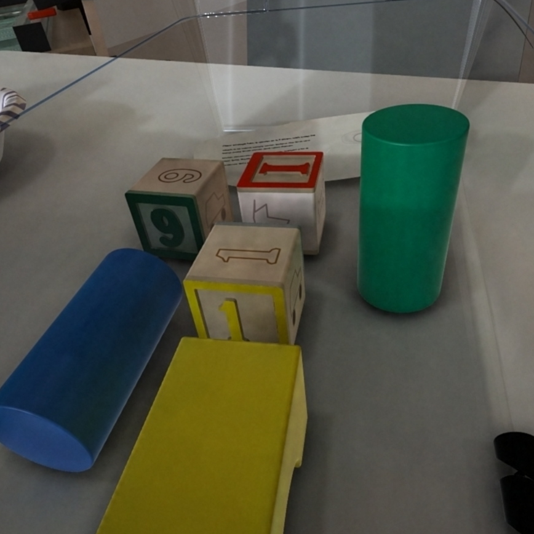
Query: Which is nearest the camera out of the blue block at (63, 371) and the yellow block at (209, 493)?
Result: the yellow block
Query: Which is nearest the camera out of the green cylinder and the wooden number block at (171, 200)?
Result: the green cylinder
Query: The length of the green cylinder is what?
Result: 6.5 centimeters
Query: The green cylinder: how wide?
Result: 2.8 centimeters
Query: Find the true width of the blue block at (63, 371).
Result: 2.8 centimeters
